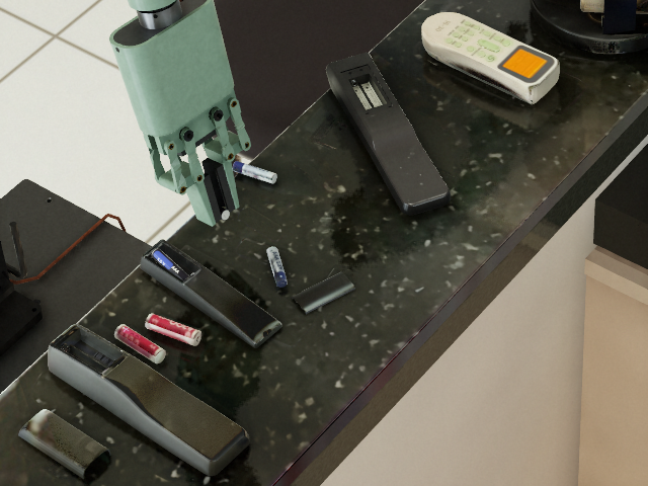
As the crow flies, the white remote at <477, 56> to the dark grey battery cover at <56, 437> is 0.6 m.
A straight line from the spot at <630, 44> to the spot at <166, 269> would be 0.5 m long.
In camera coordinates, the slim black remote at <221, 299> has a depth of 2.0 m.
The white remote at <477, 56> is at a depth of 2.2 m.
